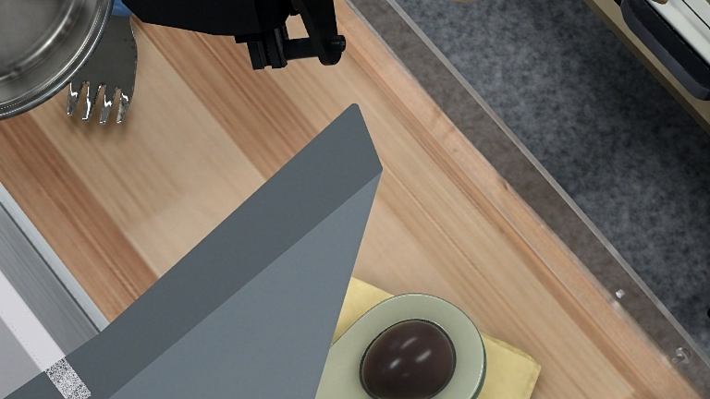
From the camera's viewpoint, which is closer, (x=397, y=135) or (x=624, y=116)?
(x=397, y=135)

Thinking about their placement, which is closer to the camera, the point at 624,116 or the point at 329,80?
the point at 329,80

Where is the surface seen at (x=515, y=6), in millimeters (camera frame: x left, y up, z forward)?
(-137, 165, 1447)

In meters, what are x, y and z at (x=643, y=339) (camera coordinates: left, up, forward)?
(-0.116, -0.056, 0.677)

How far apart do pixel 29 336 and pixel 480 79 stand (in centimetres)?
120.8

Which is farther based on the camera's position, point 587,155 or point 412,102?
point 587,155

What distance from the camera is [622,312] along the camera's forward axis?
68.0 centimetres

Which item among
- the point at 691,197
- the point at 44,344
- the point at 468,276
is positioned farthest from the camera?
the point at 691,197

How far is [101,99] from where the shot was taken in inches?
27.28

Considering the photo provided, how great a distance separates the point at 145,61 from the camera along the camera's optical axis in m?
0.703

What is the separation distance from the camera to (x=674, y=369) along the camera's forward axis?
2.206ft

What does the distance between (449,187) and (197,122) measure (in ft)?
0.351

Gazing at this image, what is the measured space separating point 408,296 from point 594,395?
90 millimetres

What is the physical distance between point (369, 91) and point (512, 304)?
109mm

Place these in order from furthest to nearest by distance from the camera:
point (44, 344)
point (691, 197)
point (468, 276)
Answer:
point (691, 197), point (468, 276), point (44, 344)

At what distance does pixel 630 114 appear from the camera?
1.415 m

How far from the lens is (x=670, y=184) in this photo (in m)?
1.392

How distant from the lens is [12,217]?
23.5cm

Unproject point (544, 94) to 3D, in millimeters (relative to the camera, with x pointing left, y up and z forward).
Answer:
(-158, 88, 1414)

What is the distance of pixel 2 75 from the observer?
1.901ft

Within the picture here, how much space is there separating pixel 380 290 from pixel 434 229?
1.53 inches

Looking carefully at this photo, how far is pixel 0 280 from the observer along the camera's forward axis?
0.728ft

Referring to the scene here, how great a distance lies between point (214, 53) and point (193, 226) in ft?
0.263
